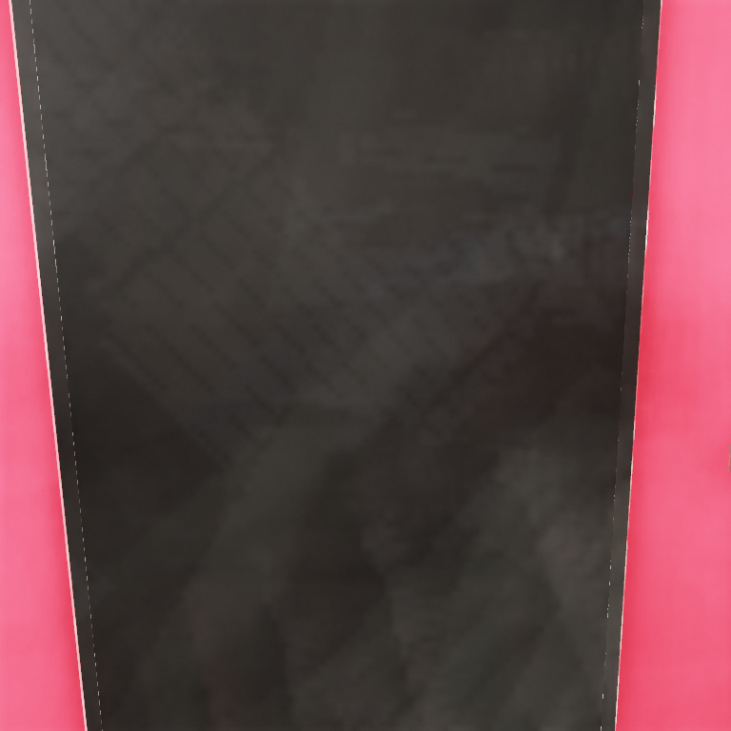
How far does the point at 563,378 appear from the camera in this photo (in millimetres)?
83

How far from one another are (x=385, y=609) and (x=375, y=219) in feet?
0.150

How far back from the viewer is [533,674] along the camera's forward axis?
9.1cm

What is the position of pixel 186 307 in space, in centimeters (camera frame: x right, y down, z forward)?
(-1.9, -0.6, 7.9)

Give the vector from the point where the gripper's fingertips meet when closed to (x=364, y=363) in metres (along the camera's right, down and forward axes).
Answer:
(0.001, -0.003, 0.003)

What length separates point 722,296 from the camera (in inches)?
3.59

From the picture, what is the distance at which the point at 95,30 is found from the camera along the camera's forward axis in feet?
0.240

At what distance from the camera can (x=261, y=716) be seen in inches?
3.54

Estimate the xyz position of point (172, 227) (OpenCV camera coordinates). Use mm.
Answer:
(-20, -15, 78)

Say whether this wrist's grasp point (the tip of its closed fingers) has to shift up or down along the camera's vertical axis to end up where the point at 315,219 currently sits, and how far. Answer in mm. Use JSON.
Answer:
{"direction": "up", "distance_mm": 19}

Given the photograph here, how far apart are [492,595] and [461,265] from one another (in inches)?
1.56

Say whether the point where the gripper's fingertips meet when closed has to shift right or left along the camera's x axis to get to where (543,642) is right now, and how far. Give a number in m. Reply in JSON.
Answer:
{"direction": "right", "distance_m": 0.023}

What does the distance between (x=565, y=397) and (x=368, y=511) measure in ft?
0.086

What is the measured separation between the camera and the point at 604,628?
0.090m

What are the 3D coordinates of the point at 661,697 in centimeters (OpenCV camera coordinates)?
(4.1, 4.6, 10.3)

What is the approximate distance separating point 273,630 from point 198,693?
1.2 cm

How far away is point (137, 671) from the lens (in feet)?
0.288

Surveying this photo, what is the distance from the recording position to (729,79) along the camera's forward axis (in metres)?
0.086

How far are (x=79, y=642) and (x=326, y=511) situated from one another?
1.32 inches

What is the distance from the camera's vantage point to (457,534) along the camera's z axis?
0.283 feet

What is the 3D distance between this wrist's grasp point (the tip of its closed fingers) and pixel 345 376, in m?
0.004

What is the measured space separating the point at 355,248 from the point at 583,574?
47 mm
